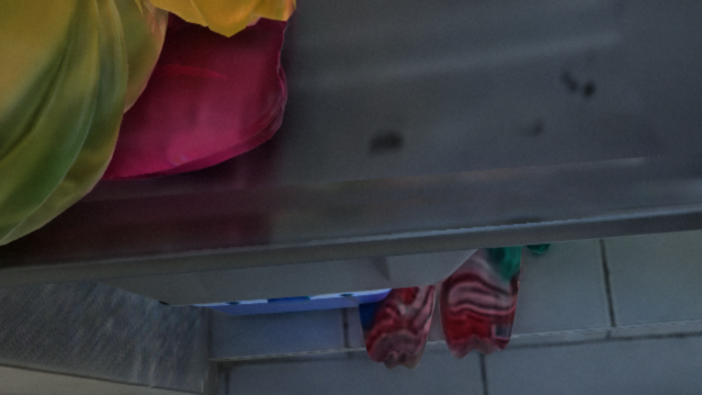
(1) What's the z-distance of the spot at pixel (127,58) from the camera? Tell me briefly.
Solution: I'd say 22 centimeters.
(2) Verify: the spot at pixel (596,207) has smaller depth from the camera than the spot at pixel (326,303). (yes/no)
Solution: yes
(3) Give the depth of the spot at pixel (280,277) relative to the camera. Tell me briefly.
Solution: Close to 63 centimeters.
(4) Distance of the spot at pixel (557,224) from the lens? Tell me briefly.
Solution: About 25 centimeters from the camera.
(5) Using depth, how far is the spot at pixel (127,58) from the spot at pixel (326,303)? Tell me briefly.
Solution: 82 centimeters or so.
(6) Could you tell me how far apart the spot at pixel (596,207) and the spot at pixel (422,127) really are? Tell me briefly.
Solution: That's roughly 6 centimeters.
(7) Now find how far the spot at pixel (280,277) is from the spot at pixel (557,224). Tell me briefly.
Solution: Around 40 centimeters.
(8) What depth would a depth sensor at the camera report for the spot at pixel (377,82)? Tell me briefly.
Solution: I'd estimate 27 centimeters.
